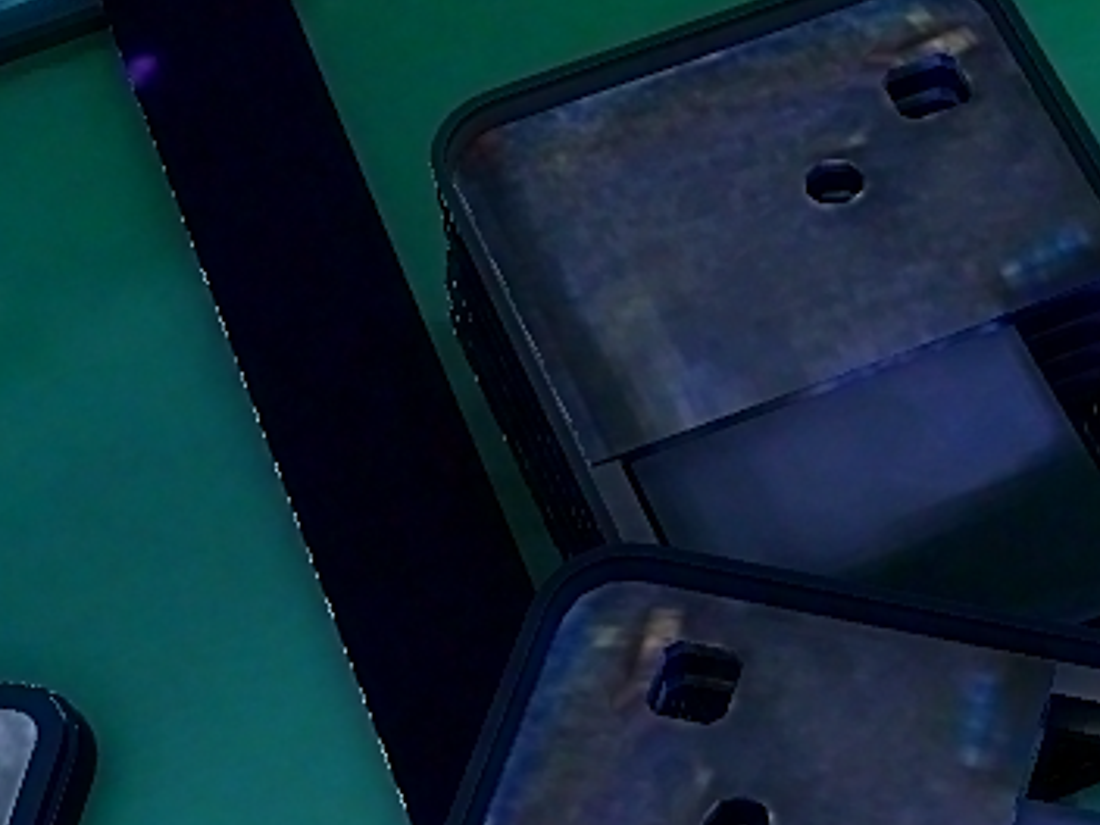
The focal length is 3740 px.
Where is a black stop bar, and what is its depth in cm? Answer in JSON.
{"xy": [329, 426], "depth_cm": 48.2}
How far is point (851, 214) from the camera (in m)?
0.445
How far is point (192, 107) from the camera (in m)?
0.511
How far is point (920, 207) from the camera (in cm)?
44.5
